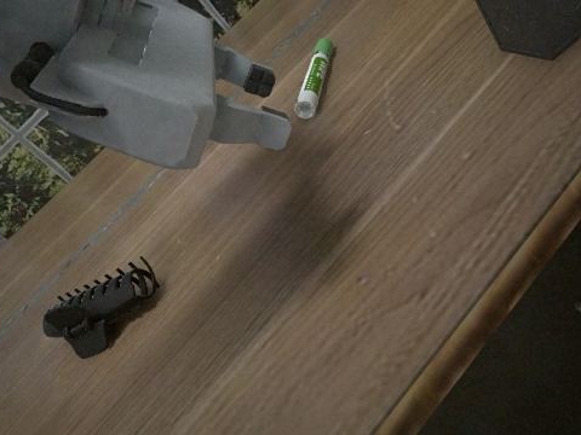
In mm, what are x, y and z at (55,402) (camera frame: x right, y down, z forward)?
(-170, 134, 455)

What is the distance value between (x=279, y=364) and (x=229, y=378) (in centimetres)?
3.5

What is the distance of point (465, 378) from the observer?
4.347 ft

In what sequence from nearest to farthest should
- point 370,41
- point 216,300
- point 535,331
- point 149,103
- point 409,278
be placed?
point 149,103 → point 409,278 → point 216,300 → point 370,41 → point 535,331

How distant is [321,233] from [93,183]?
494mm

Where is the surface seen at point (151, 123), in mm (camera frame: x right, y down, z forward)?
(-63, -42, 285)

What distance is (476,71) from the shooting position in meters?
0.43

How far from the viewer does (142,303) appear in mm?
468

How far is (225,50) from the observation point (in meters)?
0.42

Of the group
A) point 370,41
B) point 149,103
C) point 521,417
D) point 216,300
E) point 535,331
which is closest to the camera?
point 149,103

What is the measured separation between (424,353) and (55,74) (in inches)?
8.30

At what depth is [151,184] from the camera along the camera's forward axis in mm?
670

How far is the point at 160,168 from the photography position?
69.0cm

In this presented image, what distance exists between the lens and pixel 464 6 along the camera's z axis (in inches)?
20.35

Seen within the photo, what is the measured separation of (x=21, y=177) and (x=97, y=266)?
342 millimetres

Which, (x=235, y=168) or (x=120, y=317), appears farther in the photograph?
(x=235, y=168)

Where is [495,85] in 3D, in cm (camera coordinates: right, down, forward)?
(13.2, -8.5, 40.4)

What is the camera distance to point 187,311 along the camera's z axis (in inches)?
17.12

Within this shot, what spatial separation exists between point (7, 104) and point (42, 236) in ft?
0.65

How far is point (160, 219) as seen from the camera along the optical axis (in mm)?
585

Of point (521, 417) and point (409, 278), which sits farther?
point (521, 417)

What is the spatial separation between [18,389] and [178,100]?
34.0 centimetres

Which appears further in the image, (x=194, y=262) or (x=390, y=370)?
(x=194, y=262)
